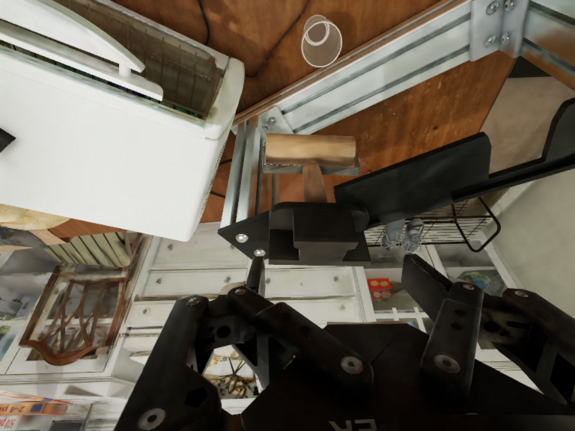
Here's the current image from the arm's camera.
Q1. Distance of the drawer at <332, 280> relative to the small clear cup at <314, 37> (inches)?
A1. 58.2

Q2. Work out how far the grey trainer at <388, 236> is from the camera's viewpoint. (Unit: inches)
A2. 59.5

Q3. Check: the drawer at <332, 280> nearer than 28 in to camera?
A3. No

